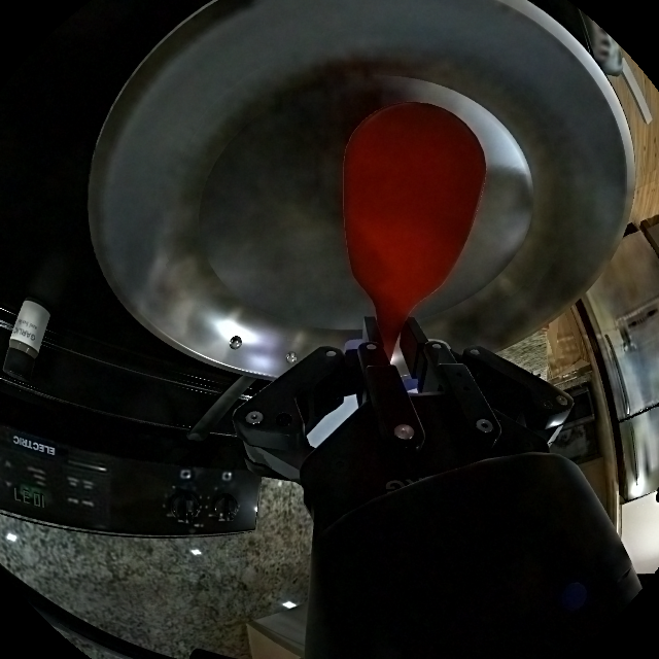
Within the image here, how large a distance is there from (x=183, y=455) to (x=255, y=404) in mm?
371

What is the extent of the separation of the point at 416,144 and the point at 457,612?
121 millimetres

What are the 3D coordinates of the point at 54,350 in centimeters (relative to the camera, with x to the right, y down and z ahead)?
(-38.6, 3.0, 25.6)

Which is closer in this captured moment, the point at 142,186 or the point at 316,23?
the point at 316,23

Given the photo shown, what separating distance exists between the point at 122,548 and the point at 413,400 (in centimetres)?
53.1

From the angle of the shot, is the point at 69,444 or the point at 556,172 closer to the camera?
the point at 556,172

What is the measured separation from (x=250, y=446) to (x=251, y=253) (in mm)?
125

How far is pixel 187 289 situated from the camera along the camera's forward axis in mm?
180

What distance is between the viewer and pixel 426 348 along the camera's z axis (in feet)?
0.406

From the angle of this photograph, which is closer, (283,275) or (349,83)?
(349,83)

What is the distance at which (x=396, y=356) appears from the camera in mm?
288

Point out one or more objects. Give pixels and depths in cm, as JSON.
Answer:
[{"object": "spice jar", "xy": [29, 344], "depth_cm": 17.9}, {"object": "range knob", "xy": [230, 504], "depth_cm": 36.3}, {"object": "red spatula", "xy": [403, 254], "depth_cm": 12.3}]

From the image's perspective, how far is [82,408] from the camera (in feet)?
0.934

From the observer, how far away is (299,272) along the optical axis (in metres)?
0.191

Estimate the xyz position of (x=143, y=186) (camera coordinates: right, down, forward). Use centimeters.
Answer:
(-8.3, -6.3, 9.4)

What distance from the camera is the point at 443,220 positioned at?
0.343 feet

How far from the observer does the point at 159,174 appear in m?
0.096

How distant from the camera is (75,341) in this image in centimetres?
28.2
